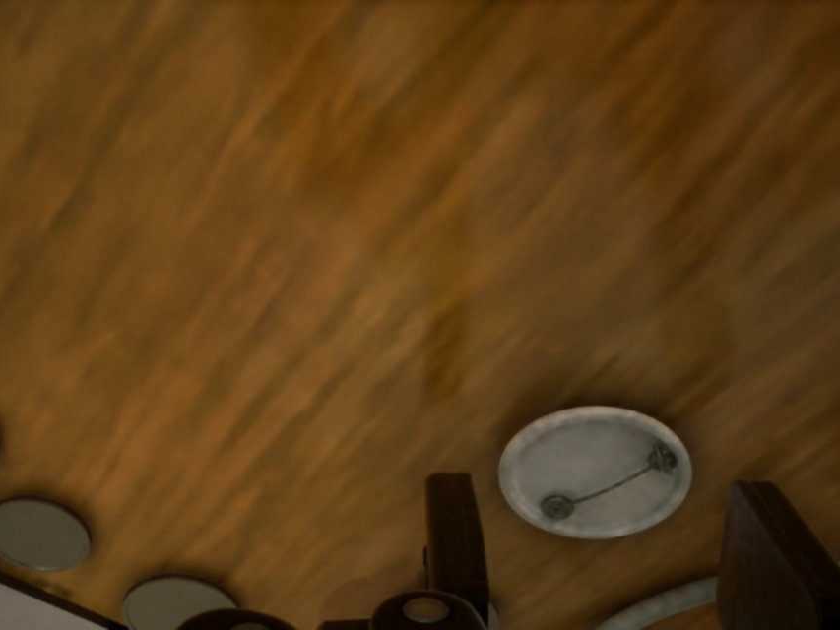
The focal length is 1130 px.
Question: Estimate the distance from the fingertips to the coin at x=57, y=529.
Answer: About 8.8 cm from the coin at x=57, y=529.

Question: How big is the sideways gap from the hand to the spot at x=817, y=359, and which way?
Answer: 3.3 cm right, more or less.

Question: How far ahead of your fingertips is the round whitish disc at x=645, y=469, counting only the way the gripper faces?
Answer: 0.6 cm.

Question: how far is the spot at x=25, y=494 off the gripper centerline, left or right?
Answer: Best guess: 9.0 cm left.

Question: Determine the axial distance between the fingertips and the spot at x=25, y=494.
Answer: 2.0 cm.

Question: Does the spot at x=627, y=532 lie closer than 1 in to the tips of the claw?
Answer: Yes

